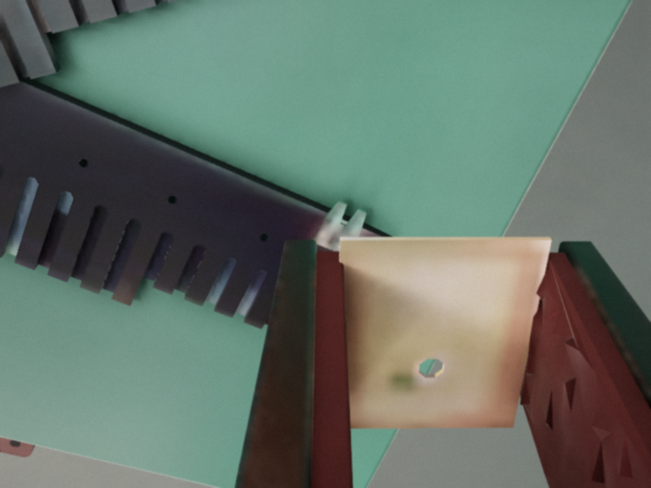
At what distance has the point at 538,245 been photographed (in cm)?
7.8

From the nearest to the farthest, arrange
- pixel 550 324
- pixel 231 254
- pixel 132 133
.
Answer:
pixel 550 324, pixel 132 133, pixel 231 254

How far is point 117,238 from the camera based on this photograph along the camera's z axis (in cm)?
22.3

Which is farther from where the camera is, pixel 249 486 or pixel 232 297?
pixel 232 297

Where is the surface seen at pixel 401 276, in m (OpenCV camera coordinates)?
(0.008, 0.004, 0.080)

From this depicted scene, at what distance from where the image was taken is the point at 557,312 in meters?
0.075

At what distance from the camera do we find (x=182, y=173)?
21.1 centimetres

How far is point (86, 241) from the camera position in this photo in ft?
0.745

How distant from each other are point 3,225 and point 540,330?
0.608 feet

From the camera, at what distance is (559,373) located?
75 millimetres

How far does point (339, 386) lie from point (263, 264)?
0.167 metres

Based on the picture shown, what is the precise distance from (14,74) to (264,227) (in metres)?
0.080

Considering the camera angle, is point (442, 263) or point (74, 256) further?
point (74, 256)

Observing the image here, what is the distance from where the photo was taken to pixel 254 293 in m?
0.237

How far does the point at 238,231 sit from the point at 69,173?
52mm

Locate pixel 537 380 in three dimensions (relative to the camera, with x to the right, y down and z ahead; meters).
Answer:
(0.024, 0.016, 0.083)

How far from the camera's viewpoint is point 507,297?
0.082m

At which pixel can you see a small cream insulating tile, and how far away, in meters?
(470, 309), 0.082 meters
